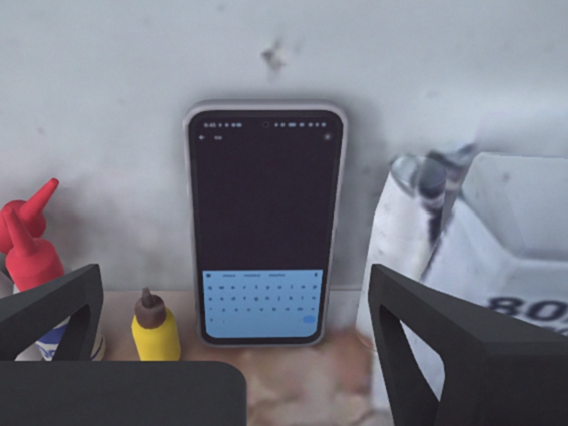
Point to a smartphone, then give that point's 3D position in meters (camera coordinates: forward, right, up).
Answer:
(261, 162), at (0.273, -0.012, 0.026)

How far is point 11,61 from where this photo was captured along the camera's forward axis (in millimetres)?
238

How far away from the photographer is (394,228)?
286mm

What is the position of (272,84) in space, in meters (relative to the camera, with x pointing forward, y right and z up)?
(0.258, -0.006, 0.063)

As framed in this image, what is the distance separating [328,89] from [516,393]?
0.616ft

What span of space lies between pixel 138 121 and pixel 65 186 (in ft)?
0.226

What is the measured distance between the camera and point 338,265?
37.5cm

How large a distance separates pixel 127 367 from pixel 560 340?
79mm

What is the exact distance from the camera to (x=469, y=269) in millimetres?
216

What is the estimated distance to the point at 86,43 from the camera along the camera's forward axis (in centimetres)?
23.4

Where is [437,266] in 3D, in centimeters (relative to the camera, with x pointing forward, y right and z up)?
(25.5, 7.2, -2.5)

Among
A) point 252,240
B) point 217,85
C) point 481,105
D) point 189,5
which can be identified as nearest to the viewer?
point 189,5

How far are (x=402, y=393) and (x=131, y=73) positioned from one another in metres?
0.185

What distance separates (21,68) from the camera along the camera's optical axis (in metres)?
0.241

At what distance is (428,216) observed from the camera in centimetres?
27.9

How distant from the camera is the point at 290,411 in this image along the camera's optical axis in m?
0.328

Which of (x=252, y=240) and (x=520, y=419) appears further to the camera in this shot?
(x=252, y=240)

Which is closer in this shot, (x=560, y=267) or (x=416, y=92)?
(x=560, y=267)
